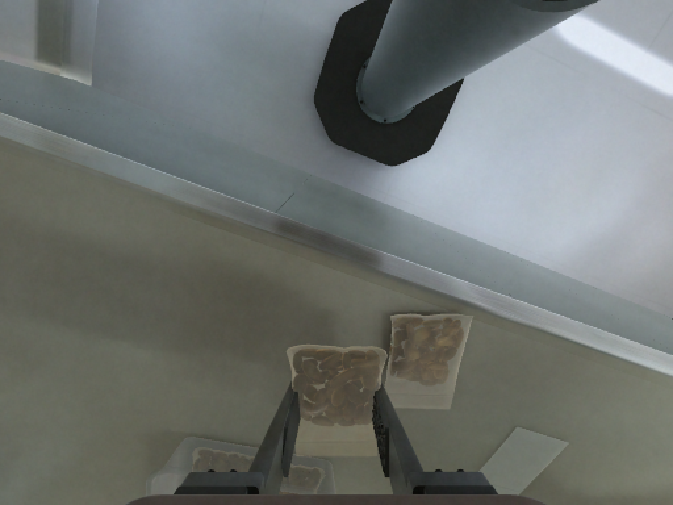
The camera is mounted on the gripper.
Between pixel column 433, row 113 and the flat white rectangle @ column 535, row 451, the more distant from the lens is pixel column 433, row 113.
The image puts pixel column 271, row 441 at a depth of 12.4 cm.
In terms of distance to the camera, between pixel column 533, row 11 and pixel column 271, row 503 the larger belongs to pixel column 533, row 11.
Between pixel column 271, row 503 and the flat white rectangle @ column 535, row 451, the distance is 30.6 cm.
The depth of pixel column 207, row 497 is 8.3 cm.
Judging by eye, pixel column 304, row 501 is 8.1 cm from the camera.
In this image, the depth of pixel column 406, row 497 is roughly 8.3 cm.
